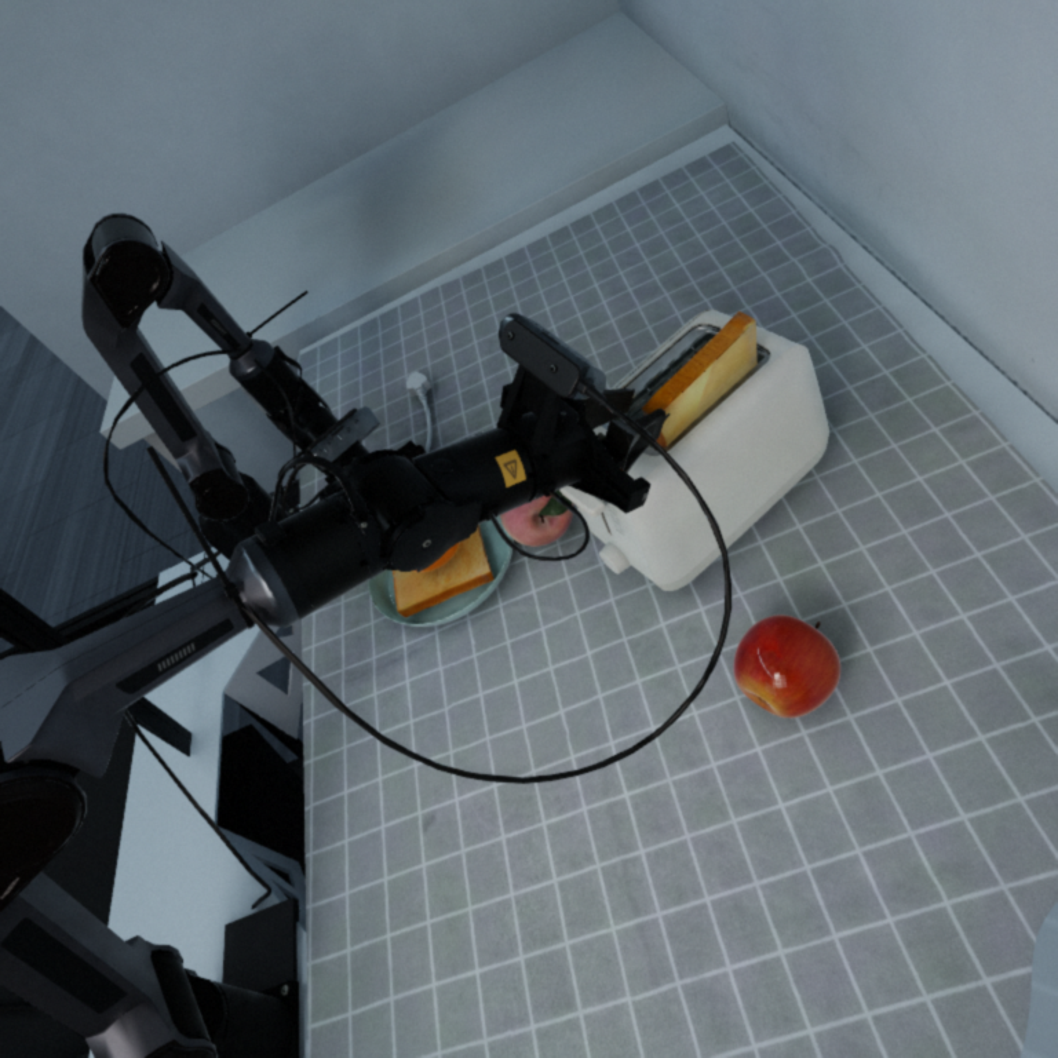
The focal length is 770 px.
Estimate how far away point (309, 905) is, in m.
0.710
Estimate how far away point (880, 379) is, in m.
0.809
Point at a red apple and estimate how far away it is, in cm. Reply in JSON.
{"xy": [799, 666], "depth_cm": 58.8}
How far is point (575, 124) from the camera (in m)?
1.370
